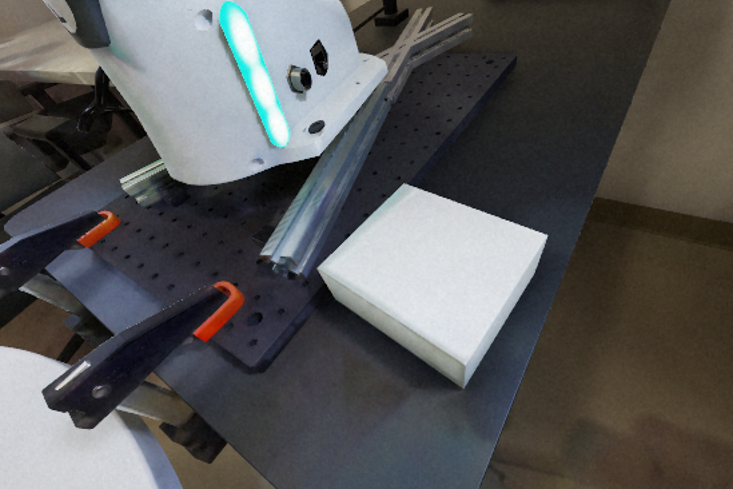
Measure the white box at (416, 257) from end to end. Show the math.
Actual size ≈ 10.6 cm
Edge pixels: (362, 224), (508, 314)
Apparent size = √((508 - 362)² + (314 - 224)²) = 172 px
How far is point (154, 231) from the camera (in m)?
0.280
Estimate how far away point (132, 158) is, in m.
0.414
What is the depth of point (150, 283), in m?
0.238
